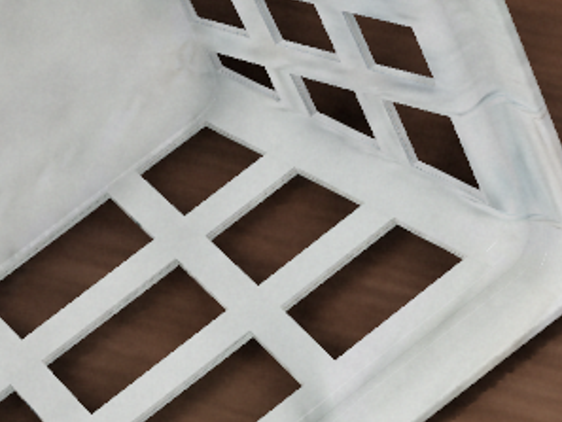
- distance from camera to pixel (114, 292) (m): 0.388
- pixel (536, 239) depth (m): 0.379
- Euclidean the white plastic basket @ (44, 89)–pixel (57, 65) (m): 0.004
